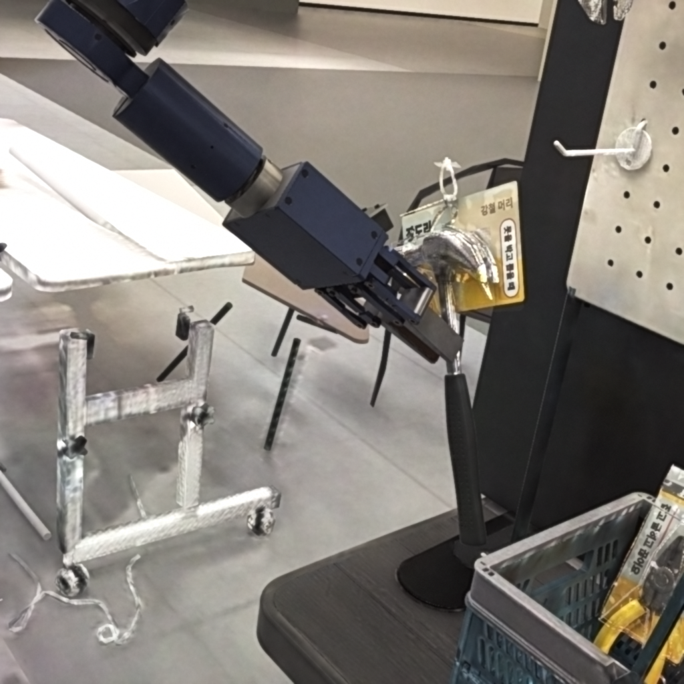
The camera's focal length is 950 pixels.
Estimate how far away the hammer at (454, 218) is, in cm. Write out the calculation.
Physical size ≈ 12.1 cm
Edges: (451, 162), (460, 313)
Apparent size = sqrt((460 - 451)^2 + (313 - 162)^2) = 151 px
Depth = focal length * physical size / apparent size = 950 * 12.1 / 151 = 76.1 cm
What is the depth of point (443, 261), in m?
0.726
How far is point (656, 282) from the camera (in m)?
0.758
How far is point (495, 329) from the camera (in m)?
0.969
